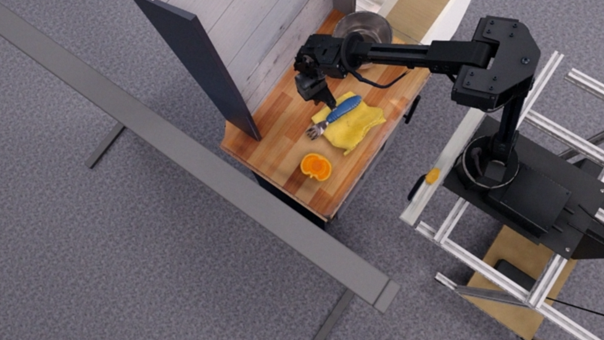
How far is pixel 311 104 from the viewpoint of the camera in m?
0.847

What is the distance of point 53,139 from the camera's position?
1.550 m

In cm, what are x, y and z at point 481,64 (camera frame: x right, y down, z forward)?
(19.8, -11.6, 45.0)

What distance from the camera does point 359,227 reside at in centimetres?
137.2

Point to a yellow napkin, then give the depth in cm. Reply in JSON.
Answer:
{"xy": [354, 129], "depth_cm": 80.2}

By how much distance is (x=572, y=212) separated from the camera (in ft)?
2.364

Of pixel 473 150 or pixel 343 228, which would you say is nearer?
pixel 473 150

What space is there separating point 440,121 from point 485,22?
1008mm

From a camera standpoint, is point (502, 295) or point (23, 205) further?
point (23, 205)

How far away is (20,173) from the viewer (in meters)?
1.530

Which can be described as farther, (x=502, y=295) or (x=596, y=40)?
(x=596, y=40)

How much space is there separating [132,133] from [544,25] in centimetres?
155.5

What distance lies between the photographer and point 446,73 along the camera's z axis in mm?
494

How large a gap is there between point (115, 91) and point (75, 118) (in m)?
1.097

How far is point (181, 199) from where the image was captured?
1451mm

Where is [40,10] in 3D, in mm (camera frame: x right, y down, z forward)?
(-1068, -650, 1692)

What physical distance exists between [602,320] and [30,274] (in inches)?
73.87

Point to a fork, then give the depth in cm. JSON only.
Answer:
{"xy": [331, 116], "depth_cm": 81.3}

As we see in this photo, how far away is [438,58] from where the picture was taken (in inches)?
18.77

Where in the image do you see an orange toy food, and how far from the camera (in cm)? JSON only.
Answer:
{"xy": [309, 166], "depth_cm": 78.4}
